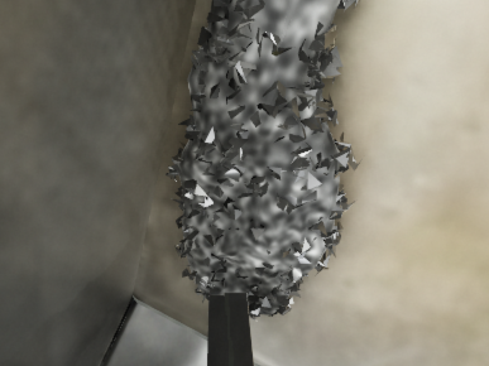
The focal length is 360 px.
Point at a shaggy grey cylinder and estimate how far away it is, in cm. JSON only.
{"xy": [247, 230], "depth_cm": 11.9}
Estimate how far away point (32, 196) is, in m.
0.076
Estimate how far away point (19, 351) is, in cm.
10.2
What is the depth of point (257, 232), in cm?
11.3
